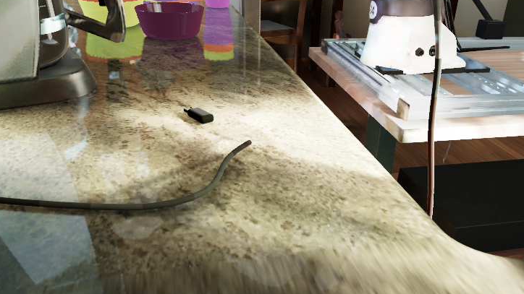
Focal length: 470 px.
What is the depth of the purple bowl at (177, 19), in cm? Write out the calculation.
Physical size: about 10.5 cm
Opposite edges: (138, 20), (201, 20)
Apparent size = 201 - 138 = 63 px
Distance from the camera = focal length * physical size / apparent size = 470 * 10.5 / 63 = 78.3 cm
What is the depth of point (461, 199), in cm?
122.9
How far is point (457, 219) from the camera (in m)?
1.142
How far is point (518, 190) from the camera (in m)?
1.286
